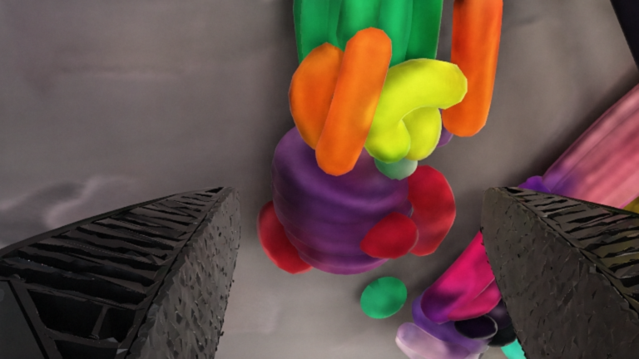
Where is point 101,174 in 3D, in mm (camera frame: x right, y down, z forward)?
(-45, -1, 140)

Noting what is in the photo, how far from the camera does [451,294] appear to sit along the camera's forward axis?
16.1 cm

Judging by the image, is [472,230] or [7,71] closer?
[7,71]

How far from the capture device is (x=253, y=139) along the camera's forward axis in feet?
0.474

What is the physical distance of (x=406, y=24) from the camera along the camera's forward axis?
112 mm

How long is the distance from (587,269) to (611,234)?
16 mm

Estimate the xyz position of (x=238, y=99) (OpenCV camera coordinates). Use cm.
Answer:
(-1.7, -1.6, 13.7)

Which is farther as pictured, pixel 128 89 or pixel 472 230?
pixel 472 230

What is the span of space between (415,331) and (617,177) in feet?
0.203

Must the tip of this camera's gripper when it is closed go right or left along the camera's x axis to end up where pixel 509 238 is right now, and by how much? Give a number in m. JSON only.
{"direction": "right", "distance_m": 0.024}

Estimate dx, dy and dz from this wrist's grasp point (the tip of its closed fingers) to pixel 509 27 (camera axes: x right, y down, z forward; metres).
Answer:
(0.033, -0.037, 0.011)

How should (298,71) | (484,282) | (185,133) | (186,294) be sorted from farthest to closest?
(484,282) > (185,133) > (298,71) > (186,294)

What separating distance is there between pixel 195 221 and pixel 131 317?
0.027 meters

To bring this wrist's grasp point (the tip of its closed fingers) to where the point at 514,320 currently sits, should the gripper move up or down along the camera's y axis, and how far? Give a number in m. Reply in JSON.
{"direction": "down", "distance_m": 0.019}

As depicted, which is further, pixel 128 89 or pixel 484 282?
pixel 484 282

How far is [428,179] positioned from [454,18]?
0.032m

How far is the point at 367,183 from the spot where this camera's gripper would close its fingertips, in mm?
8

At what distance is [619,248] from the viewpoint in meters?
0.091

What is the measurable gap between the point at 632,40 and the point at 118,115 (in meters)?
0.098

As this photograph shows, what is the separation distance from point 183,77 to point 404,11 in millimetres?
46

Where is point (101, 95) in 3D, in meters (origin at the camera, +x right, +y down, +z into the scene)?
(-0.041, -0.016, 0.128)

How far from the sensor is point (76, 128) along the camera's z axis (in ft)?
0.430

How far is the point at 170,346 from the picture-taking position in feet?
0.266

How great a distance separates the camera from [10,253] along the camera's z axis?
0.088 metres

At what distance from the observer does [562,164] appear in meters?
0.163

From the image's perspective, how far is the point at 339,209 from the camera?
0.420 feet

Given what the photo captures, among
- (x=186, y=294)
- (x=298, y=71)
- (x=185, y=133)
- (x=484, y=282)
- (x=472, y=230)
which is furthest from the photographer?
(x=472, y=230)
